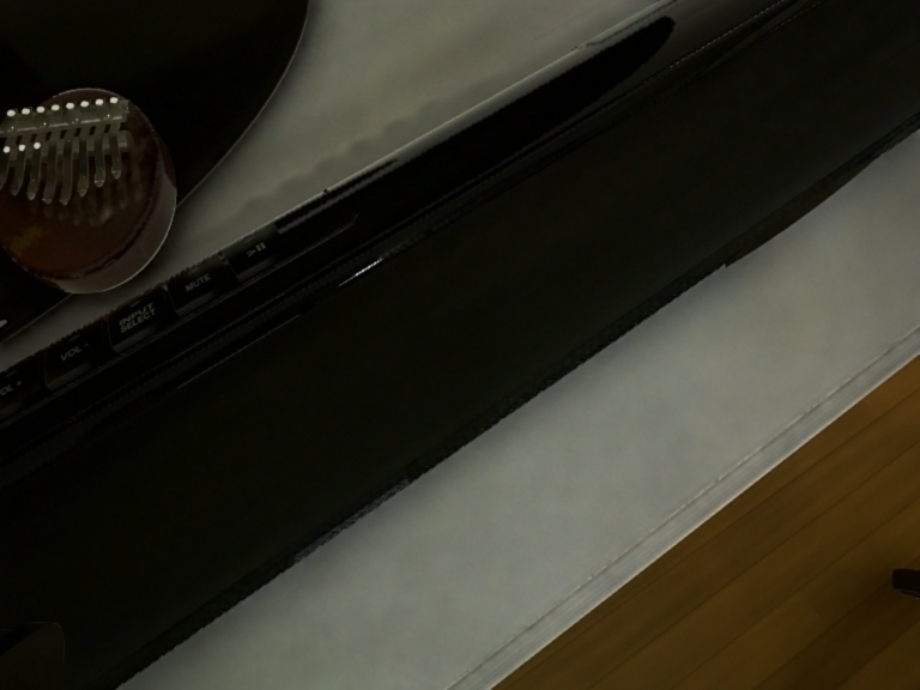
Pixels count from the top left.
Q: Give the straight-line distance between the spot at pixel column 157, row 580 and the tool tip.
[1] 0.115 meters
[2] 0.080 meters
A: 2
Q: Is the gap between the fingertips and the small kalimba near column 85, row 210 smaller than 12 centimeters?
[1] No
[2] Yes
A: 1
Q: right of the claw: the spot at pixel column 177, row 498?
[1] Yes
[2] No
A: 2
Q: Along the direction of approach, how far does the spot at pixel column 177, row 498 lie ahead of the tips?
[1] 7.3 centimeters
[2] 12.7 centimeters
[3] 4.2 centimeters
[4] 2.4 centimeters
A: 3
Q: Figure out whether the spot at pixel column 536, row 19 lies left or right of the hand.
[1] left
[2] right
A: 2
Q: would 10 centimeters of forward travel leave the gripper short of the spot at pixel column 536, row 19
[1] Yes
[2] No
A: 1
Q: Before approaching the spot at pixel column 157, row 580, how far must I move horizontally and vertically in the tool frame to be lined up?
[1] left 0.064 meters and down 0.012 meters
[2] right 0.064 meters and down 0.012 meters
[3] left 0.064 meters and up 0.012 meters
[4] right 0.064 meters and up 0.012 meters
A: 1
